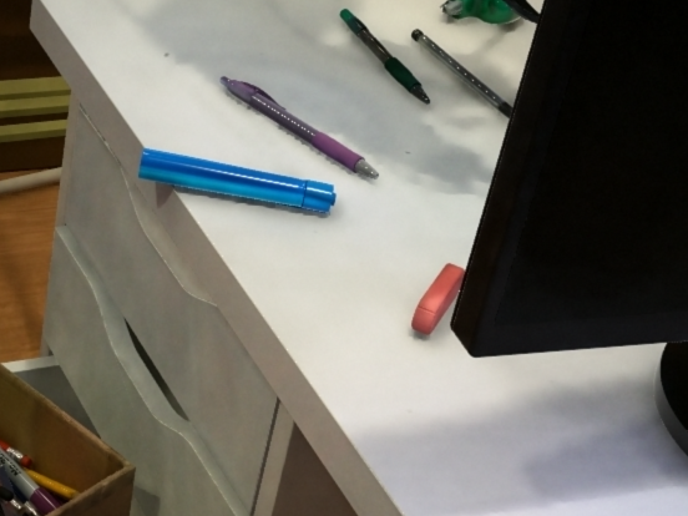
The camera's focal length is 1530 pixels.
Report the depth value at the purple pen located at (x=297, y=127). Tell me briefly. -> Depth: 100.6 centimeters.
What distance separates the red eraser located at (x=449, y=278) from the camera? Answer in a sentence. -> It's roughly 86.9 centimeters from the lens.
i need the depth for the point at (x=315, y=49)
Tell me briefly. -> About 112.8 centimeters.
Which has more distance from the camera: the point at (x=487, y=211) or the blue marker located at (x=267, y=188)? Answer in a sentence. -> The blue marker located at (x=267, y=188) is the farther one.
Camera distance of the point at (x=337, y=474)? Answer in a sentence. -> That's 78.4 centimeters.
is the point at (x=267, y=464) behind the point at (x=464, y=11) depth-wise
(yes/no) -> no
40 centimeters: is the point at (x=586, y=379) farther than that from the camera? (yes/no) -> yes
